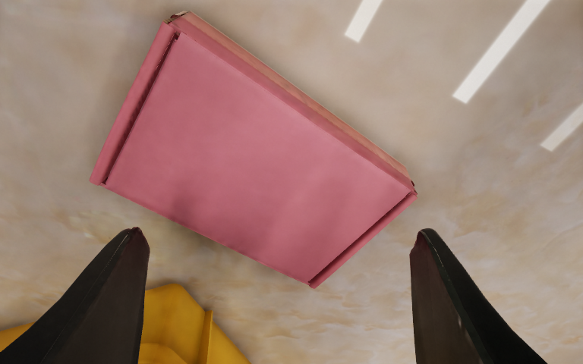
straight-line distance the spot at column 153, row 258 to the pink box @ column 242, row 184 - 4.1 inches
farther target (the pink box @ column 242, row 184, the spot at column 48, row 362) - The pink box @ column 242, row 184
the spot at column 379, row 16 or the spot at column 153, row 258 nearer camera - The spot at column 379, row 16
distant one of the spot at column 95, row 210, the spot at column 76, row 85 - The spot at column 95, row 210
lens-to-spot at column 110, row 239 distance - 7.6 inches
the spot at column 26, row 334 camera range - 2.7 inches
